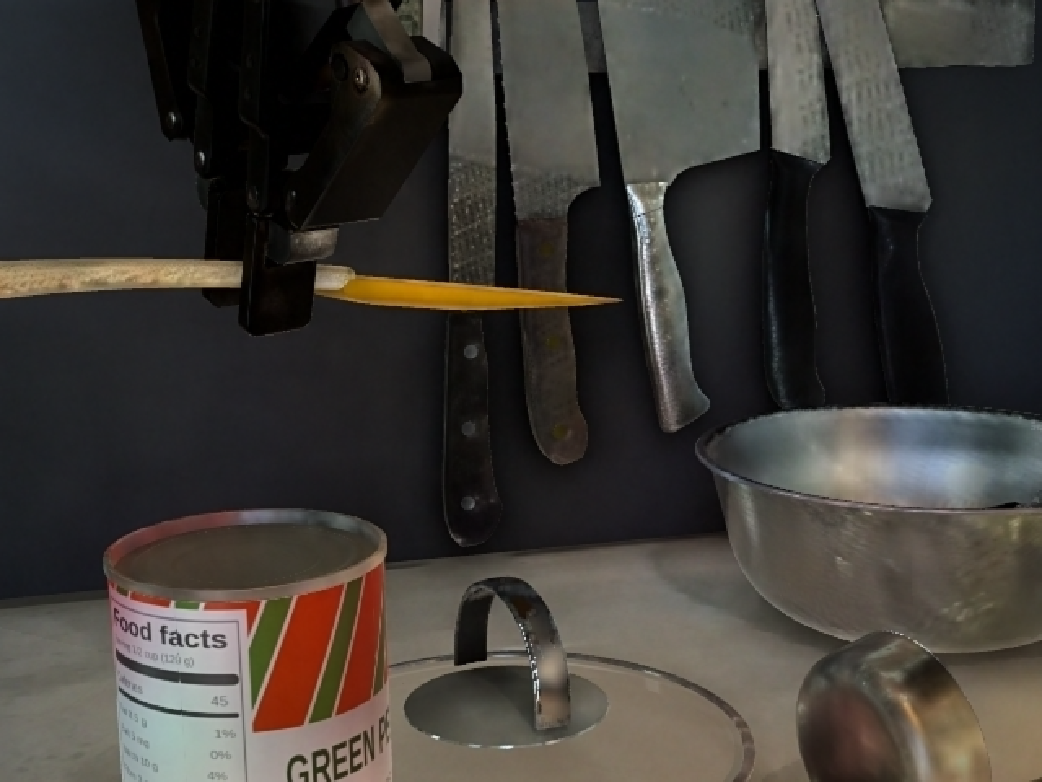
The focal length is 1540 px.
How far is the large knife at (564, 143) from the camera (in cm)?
77.9
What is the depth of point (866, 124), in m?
0.78
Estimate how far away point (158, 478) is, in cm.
73.5
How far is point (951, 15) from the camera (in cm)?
78.7
